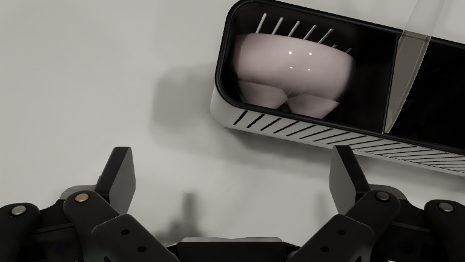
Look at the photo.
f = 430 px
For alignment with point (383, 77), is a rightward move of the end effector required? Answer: Yes.
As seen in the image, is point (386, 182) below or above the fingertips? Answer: Below.
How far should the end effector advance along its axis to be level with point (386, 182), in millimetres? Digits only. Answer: 116
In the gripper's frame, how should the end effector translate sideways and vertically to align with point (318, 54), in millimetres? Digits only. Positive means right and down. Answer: [51, -25]
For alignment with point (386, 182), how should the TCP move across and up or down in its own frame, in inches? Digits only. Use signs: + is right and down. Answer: [4.9, 3.6]
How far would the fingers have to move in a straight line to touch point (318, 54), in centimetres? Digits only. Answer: 9.1
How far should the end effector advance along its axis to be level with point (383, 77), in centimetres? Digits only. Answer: 5.7
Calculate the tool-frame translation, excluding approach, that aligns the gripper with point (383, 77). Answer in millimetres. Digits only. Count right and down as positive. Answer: [86, -16]
